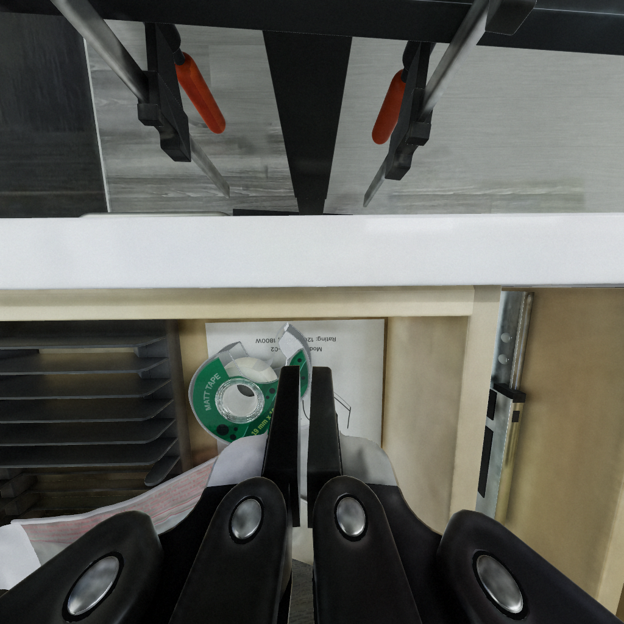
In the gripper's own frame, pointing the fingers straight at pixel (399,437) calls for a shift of 65 millimetres right and 79 millimetres down.
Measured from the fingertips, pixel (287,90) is 320 millimetres away.
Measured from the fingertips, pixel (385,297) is 46 millimetres away.
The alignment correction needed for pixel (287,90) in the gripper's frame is 26 millimetres left and 216 millimetres up.
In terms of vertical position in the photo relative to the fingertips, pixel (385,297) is further up.
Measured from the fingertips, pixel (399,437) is 109 millimetres away.
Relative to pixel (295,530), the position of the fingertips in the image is higher.
